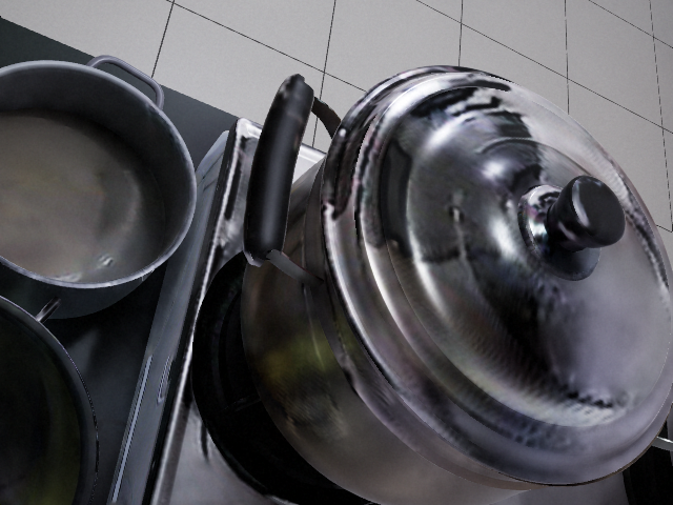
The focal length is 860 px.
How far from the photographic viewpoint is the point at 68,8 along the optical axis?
6.023 feet

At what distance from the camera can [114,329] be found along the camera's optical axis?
0.797 m

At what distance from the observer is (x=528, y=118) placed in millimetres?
565

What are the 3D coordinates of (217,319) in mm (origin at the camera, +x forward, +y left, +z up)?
(664, 93, -52)

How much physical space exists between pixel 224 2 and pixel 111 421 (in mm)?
1503

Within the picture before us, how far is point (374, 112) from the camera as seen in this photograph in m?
0.509

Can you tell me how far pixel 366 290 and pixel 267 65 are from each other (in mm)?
1672

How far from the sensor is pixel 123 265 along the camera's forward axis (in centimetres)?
77.7

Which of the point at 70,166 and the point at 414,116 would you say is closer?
the point at 414,116

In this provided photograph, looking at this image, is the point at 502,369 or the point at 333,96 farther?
the point at 333,96

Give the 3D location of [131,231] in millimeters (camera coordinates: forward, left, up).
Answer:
(795, 190, 19)

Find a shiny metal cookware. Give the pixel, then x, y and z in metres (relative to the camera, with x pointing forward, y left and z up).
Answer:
[454,303], at (0.466, -0.064, -0.028)

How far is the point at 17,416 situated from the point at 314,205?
34.6 cm

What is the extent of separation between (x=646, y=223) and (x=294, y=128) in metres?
0.256

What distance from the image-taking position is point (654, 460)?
0.836 m

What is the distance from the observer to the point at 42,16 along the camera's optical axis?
1.796 meters

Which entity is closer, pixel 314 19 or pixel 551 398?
pixel 551 398

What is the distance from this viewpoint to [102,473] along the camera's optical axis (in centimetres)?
74.0
